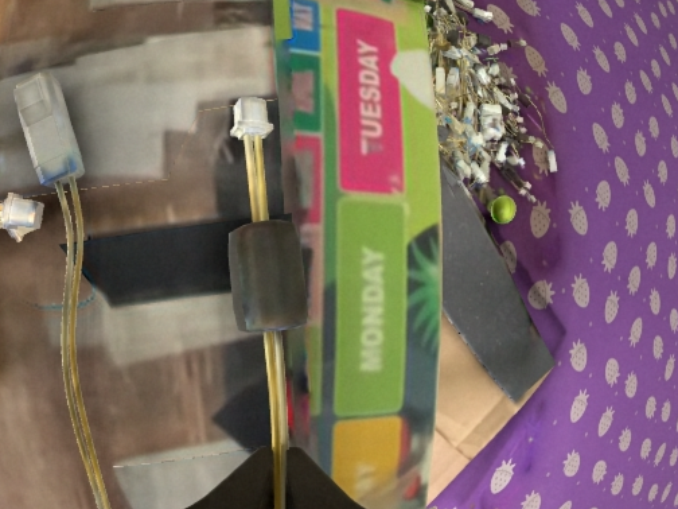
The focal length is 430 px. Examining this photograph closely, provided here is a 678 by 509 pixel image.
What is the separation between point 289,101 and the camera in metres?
0.132

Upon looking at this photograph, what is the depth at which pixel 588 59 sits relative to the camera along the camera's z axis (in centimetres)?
56.3

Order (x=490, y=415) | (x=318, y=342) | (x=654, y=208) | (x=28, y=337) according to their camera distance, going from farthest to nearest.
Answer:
(x=654, y=208)
(x=490, y=415)
(x=318, y=342)
(x=28, y=337)

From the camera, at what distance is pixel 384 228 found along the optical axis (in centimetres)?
14.1

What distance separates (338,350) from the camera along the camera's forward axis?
13.4 cm

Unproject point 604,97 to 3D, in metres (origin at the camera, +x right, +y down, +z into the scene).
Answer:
(0.425, -0.241, 0.568)

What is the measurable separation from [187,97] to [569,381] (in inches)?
23.04

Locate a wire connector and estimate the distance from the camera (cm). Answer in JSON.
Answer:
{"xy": [54, 151], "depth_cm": 7.8}

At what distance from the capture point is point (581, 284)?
20.68 inches

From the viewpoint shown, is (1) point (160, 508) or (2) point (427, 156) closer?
(1) point (160, 508)

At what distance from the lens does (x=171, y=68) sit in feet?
0.311

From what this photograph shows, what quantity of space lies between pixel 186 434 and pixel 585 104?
66.4 cm

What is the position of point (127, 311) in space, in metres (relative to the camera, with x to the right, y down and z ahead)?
(-0.049, 0.013, 0.091)

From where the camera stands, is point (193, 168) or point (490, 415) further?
point (490, 415)

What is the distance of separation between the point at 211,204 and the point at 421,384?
0.308ft

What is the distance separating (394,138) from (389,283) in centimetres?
4.9

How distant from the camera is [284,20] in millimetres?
133

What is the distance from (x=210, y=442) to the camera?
0.096 m
